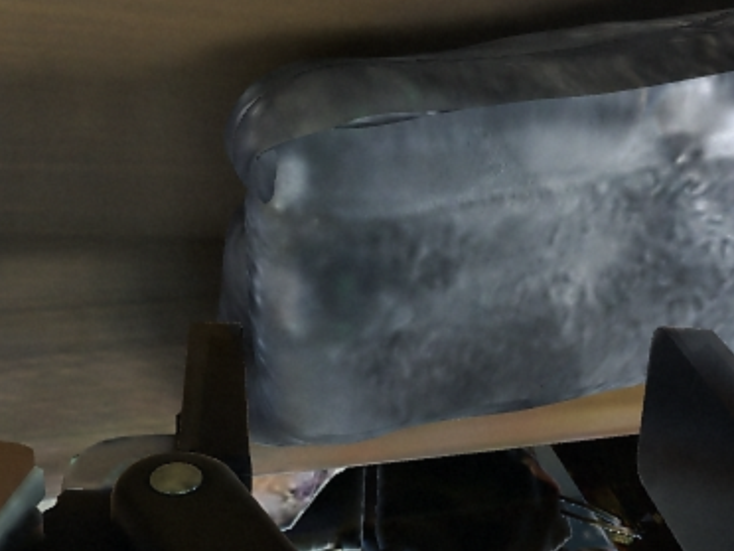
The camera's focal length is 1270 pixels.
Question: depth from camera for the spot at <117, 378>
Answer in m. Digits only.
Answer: 0.241

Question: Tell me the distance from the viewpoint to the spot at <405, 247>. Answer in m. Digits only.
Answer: 0.184

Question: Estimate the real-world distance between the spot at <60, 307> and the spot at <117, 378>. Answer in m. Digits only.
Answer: 0.027

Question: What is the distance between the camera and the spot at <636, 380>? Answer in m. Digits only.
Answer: 0.224

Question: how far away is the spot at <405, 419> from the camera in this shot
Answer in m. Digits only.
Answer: 0.205

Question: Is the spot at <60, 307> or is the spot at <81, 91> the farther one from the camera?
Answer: spot at <60, 307>

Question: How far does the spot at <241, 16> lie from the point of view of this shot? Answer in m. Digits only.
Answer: 0.189

